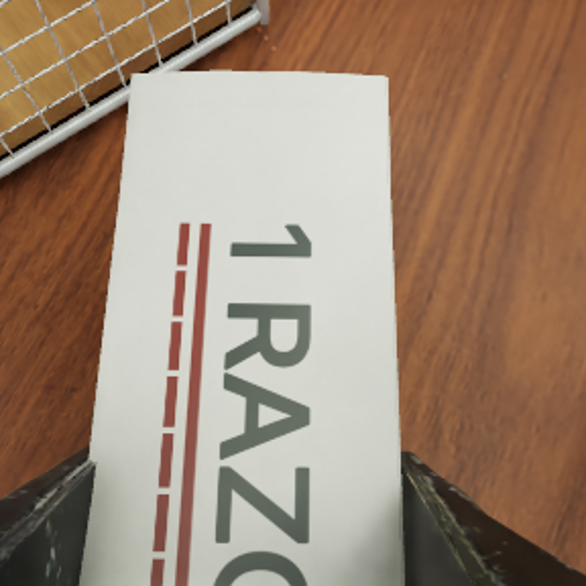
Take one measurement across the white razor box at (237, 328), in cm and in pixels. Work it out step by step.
Actual span ≈ 5.5 cm
Edge pixels: (104, 328), (396, 328)
Span in pixels = 396 − 104 = 292 px
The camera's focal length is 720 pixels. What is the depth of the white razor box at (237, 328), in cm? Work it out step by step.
Distance from the camera = focal length × actual span / span in pixels = 720 × 5.5 / 292 = 13.6 cm
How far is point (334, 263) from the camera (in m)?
0.141
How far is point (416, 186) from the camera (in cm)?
25.6
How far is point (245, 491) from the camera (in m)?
0.125
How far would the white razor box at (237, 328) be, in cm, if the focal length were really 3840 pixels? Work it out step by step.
Distance from the camera = focal length × actual span / span in pixels = 3840 × 5.5 / 292 = 72.3 cm
